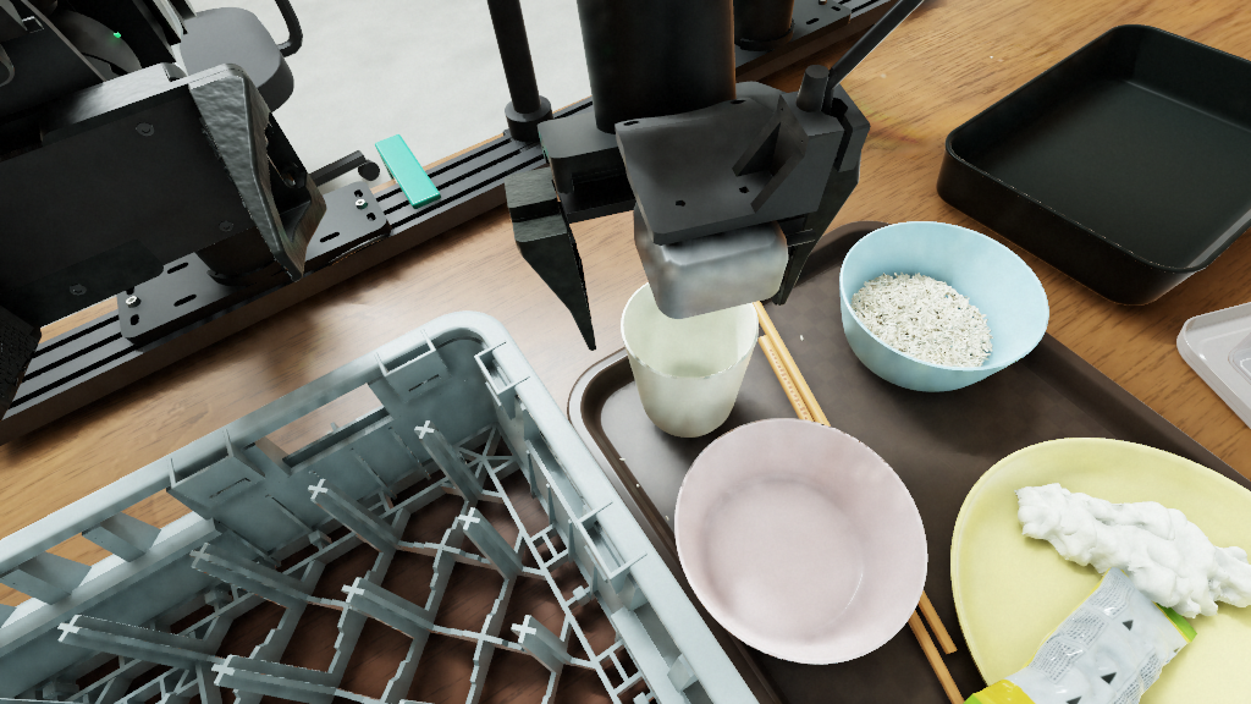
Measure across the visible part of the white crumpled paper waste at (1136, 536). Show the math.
Real span ≈ 3.9 cm
Edge pixels: (1121, 569), (1154, 502)
Span in pixels = √((1154 − 1121)² + (569 − 502)²) = 75 px
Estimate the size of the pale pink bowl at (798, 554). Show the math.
Real span ≈ 11.8 cm
Edge pixels: (719, 623), (882, 459)
Span in pixels = √((882 − 719)² + (623 − 459)²) = 231 px
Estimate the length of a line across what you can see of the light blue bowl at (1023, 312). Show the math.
Real span ≈ 12.3 cm
Edge pixels: (841, 313), (1046, 297)
Span in pixels = √((1046 − 841)² + (313 − 297)²) = 206 px
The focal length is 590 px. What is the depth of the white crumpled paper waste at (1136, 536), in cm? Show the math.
Depth = focal length × real span ÷ span in pixels = 590 × 3.9 ÷ 75 = 30.7 cm
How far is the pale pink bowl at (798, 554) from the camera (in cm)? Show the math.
Depth = focal length × real span ÷ span in pixels = 590 × 11.8 ÷ 231 = 30.1 cm
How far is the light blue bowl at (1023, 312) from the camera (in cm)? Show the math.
Depth = focal length × real span ÷ span in pixels = 590 × 12.3 ÷ 206 = 35.2 cm
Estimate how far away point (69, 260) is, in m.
0.233
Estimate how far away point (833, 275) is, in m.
0.443
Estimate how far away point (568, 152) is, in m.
0.213
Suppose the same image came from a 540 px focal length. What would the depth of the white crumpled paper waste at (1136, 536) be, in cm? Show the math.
Depth = focal length × real span ÷ span in pixels = 540 × 3.9 ÷ 75 = 28.1 cm
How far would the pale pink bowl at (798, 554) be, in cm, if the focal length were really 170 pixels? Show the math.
Depth = focal length × real span ÷ span in pixels = 170 × 11.8 ÷ 231 = 8.7 cm
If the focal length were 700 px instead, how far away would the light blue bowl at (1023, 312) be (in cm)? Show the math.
Depth = focal length × real span ÷ span in pixels = 700 × 12.3 ÷ 206 = 41.8 cm
